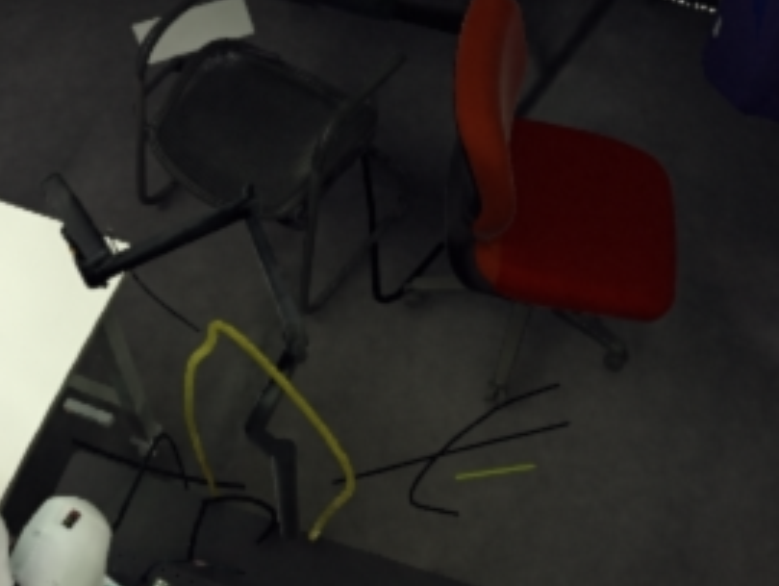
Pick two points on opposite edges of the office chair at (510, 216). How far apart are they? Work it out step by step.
Physical size: about 70.1 cm
Edge pixels: (408, 308), (602, 134)
Size in the image = sqrt((602 - 408)^2 + (308 - 134)^2) = 261 px
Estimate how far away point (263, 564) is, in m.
1.50
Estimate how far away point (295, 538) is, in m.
1.52
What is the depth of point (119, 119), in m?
2.92
